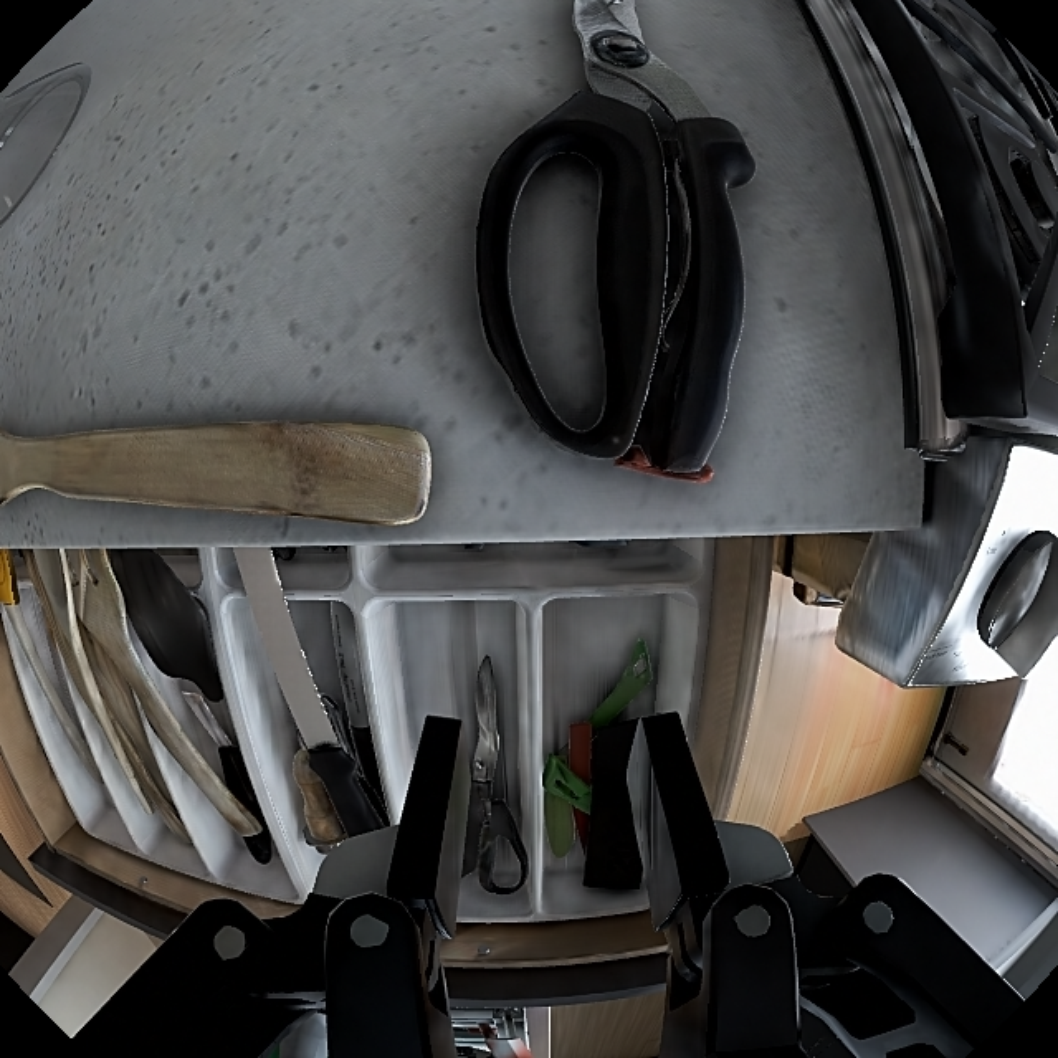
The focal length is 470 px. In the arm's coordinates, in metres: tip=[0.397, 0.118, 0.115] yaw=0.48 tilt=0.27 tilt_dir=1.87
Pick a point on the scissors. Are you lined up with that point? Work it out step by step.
Scissors: at (486, 756)
Where the gripper would land: (519, 553)
Error right in the picture ≈ -0.023 m
Error up in the picture ≈ -0.137 m
Picture right, in the arm's axes = (cos(yaw), sin(yaw)) = (cos(0.48), sin(0.48)) = (0.887, 0.462)
Picture up, in the arm's axes = (-sin(yaw), cos(yaw)) = (-0.462, 0.887)
Move = error right × picture right + error up × picture up = -0.023 × (0.887, 0.462) + (-0.137) × (-0.462, 0.887) = (0.043, -0.132) m
Target = tip + move = (0.397, 0.118) + (0.043, -0.132) = (0.440, -0.014) m
Distance to move = √(0.043² + (-0.132)²) = 0.139 m
Lined up (within 0.02 m)? 0.139 ≥ 0.02, so no
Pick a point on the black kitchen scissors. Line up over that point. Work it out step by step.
Black kitchen scissors: at (620, 83)
Where the gripper would land: (519, 553)
Error right in the picture ≈ 0.025 m
Error up in the picture ≈ 0.174 m
Picture right, in the arm's axes = (cos(yaw), sin(yaw)) = (cos(0.48), sin(0.48)) = (0.887, 0.462)
Picture up, in the arm's axes = (-sin(yaw), cos(yaw)) = (-0.462, 0.887)
Move = error right × picture right + error up × picture up = 0.025 × (0.887, 0.462) + 0.174 × (-0.462, 0.887) = (-0.058, 0.166) m
Target = tip + move = (0.397, 0.118) + (-0.058, 0.166) = (0.339, 0.284) m
Distance to move = √((-0.058)² + 0.166²) = 0.176 m
Lined up to begin with (within 0.02 m)? 0.176 ≥ 0.02, so no
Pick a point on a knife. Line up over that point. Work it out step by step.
Knife: at (271, 609)
Where the gripper would land: (519, 553)
Error right in the picture ≈ -0.139 m
Error up in the picture ≈ -0.023 m
Picture right, in the arm's axes = (cos(yaw), sin(yaw)) = (cos(0.48), sin(0.48)) = (0.887, 0.462)
Picture up, in the arm's axes = (-sin(yaw), cos(yaw)) = (-0.462, 0.887)
Move = error right × picture right + error up × picture up = -0.139 × (0.887, 0.462) + (-0.023) × (-0.462, 0.887) = (-0.113, -0.085) m
Target = tip + move = (0.397, 0.118) + (-0.113, -0.085) = (0.284, 0.033) m
Distance to move = √((-0.113)² + (-0.085)²) = 0.141 m
Lined up to begin with (within 0.02 m)? 0.141 ≥ 0.02, so no
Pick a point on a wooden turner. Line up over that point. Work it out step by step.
Wooden turner: at (95, 605)
Where the gripper would land: (519, 553)
Error right in the picture ≈ -0.286 m
Error up in the picture ≈ -0.027 m
Picture right, in the arm's axes = (cos(yaw), sin(yaw)) = (cos(0.48), sin(0.48)) = (0.887, 0.462)
Picture up, in the arm's axes = (-sin(yaw), cos(yaw)) = (-0.462, 0.887)
Move = error right × picture right + error up × picture up = -0.286 × (0.887, 0.462) + (-0.027) × (-0.462, 0.887) = (-0.241, -0.156) m
Target = tip + move = (0.397, 0.118) + (-0.241, -0.156) = (0.156, -0.038) m
Distance to move = √((-0.241)² + (-0.156)²) = 0.287 m
Lined up to begin with (within 0.02 m)? 0.287 ≥ 0.02, so no
